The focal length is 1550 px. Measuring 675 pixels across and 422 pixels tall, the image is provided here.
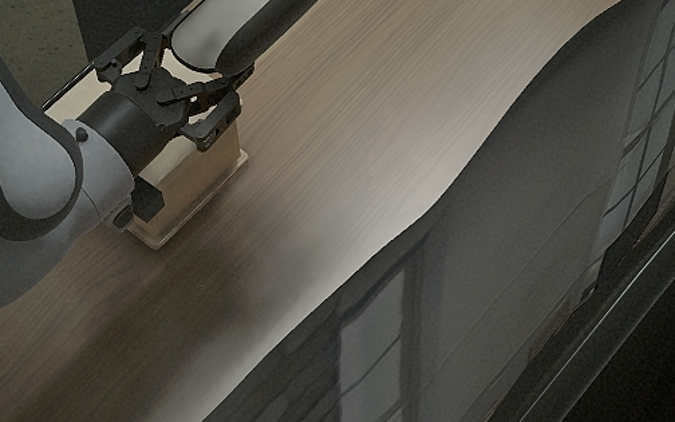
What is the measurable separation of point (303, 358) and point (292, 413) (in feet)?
0.132

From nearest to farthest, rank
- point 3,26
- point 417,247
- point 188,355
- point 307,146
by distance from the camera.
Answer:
point 417,247, point 188,355, point 307,146, point 3,26

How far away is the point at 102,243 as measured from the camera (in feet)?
5.384

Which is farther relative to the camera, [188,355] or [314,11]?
[314,11]

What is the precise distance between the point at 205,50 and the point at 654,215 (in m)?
0.544

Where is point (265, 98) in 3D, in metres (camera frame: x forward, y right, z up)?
(1.732, -0.080, 0.126)

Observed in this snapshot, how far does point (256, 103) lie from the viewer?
172.9 cm

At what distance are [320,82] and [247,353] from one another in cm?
34.2

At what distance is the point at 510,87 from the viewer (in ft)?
5.688

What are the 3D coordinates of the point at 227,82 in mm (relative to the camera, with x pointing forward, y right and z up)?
(1424, -101, 118)

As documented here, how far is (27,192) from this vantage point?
3.977ft

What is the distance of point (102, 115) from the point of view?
1379mm

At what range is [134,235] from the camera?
1.645 meters

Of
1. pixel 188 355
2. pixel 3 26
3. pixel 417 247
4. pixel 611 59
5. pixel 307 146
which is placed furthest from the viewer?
pixel 3 26

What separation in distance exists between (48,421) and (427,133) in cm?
51.2

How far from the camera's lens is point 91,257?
5.355 feet

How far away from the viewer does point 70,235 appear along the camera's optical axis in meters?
1.355

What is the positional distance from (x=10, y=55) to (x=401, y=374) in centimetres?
221.2

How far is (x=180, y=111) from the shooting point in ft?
4.627

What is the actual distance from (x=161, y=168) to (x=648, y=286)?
933 mm

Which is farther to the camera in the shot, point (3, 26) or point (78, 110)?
point (3, 26)

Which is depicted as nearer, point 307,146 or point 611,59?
point 611,59

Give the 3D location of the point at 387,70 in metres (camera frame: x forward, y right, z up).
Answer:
(1.749, 0.057, 0.159)
